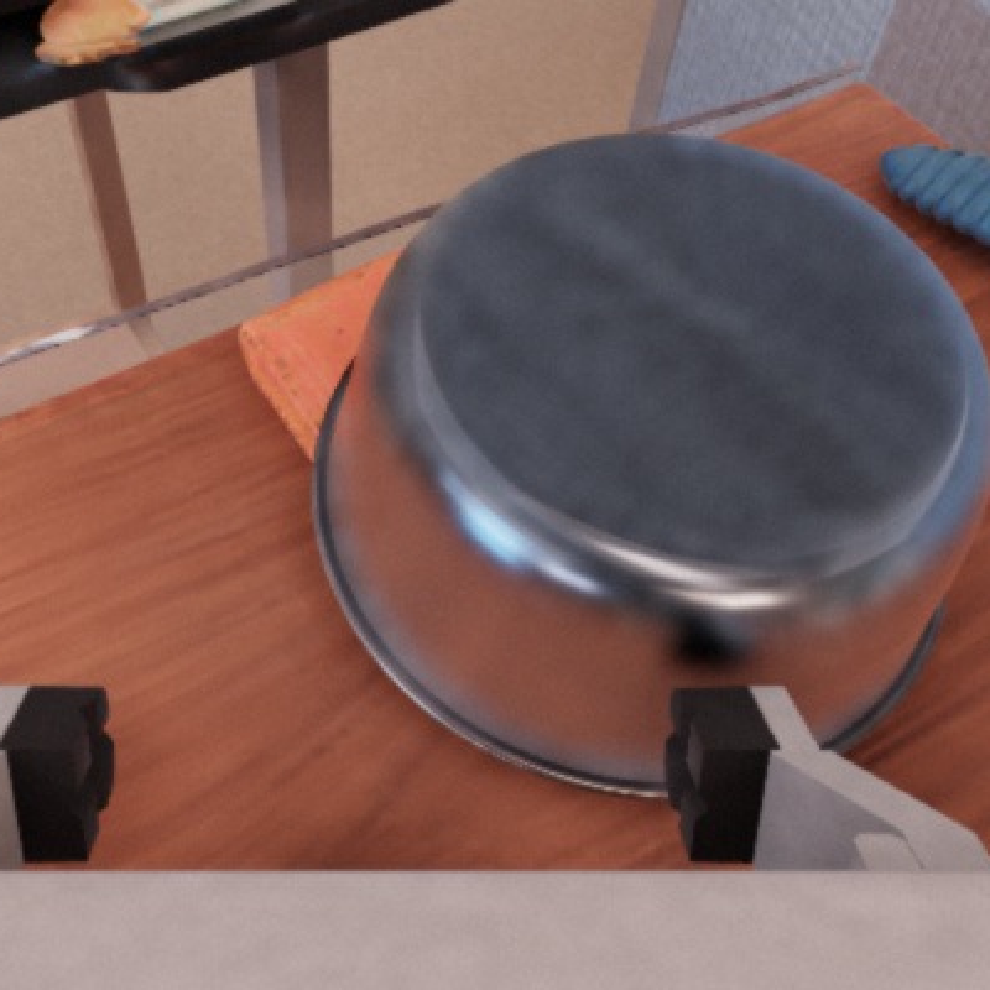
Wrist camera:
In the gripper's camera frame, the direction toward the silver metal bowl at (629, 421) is up.
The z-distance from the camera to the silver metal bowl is 0.169 m.
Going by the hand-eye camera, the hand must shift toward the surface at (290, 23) up.
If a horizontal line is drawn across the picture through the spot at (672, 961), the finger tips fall above it.
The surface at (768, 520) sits 0.060 m from the gripper's fingertips.
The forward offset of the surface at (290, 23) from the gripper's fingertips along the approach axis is 0.216 m.
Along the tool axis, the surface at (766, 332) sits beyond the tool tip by 0.036 m.
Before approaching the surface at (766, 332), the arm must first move 0.058 m to the right and 0.047 m up.
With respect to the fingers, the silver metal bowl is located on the right.
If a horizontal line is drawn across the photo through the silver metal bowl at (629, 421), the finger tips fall below it.
